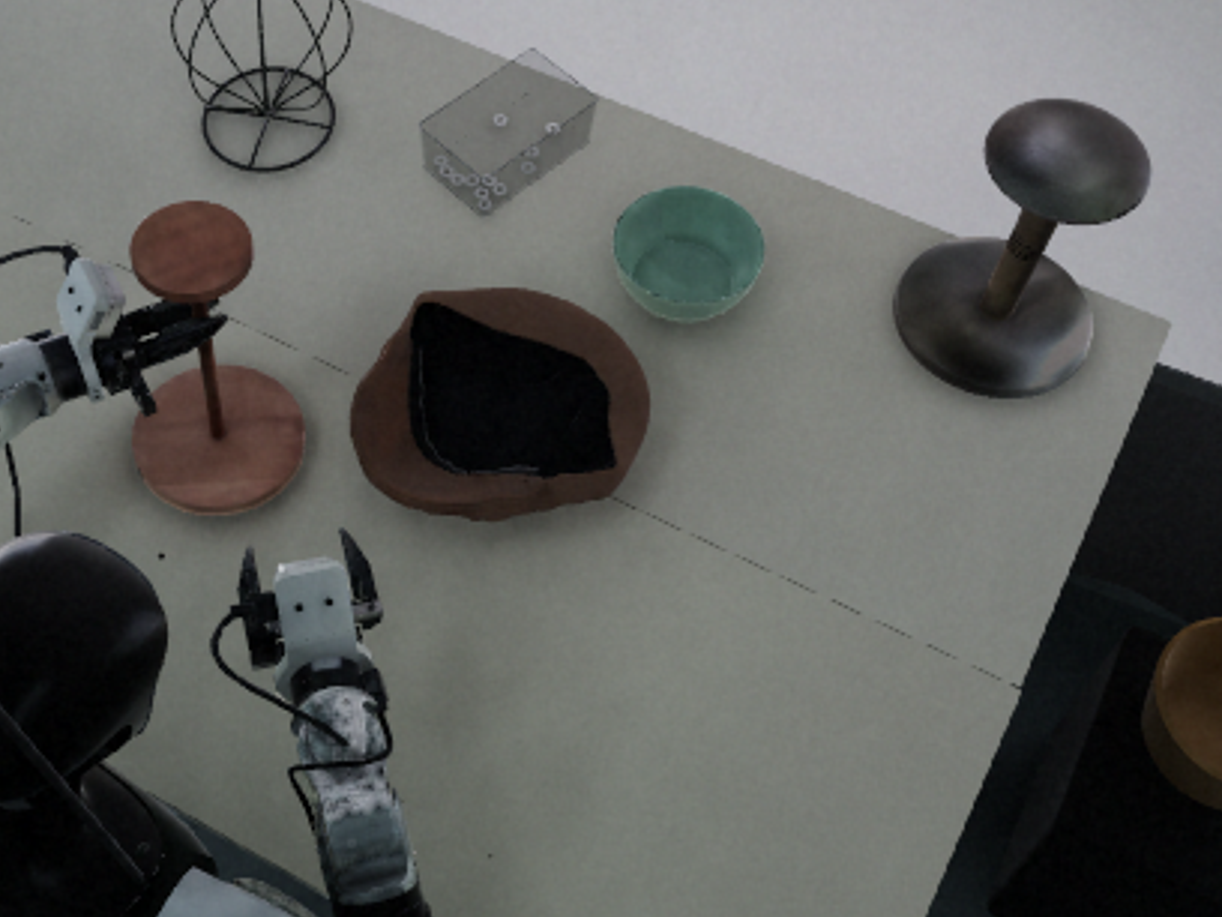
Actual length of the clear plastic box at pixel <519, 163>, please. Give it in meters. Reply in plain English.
It's about 0.16 meters long.
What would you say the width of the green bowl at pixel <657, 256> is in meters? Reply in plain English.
Around 0.13 meters, I'd say.
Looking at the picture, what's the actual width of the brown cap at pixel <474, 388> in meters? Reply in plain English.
Maybe 0.24 meters.
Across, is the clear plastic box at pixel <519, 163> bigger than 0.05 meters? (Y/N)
Y
